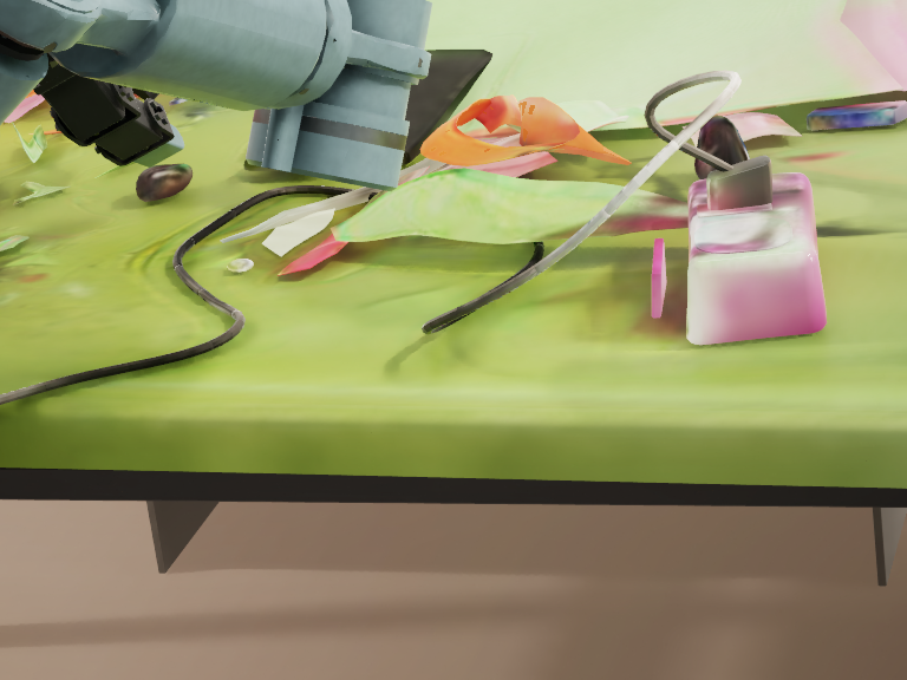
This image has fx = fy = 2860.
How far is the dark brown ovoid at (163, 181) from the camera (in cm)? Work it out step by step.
True span ≈ 2.9 cm
Opposite edges: (136, 186), (192, 176)
Apparent span = √((192 - 136)² + (186 - 176)²) = 57 px
Distance = focal length · true span / apparent span = 2860 · 2.9 / 57 = 145.5 cm
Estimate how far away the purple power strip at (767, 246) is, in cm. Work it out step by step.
True span ≈ 5.3 cm
Opposite edges: (688, 255), (816, 241)
Apparent span = √((816 - 688)² + (255 - 241)²) = 129 px
Distance = focal length · true span / apparent span = 2860 · 5.3 / 129 = 117.5 cm
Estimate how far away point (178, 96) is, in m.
1.044
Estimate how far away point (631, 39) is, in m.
1.501
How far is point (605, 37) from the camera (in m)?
1.511
